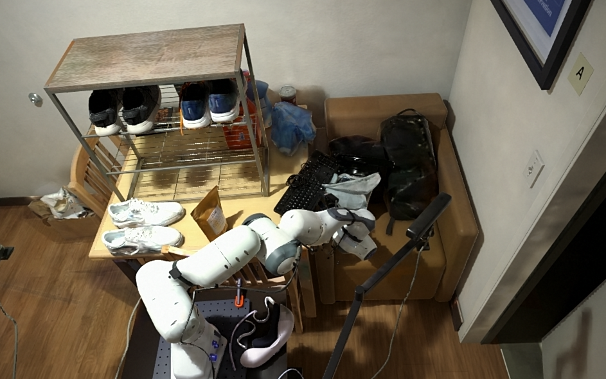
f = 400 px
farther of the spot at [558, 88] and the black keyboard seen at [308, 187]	the black keyboard seen at [308, 187]
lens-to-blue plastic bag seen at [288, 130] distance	6.1 feet
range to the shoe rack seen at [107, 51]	4.6 feet
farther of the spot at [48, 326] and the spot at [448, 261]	the spot at [48, 326]
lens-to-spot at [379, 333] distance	6.8 feet
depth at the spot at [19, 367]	7.0 feet
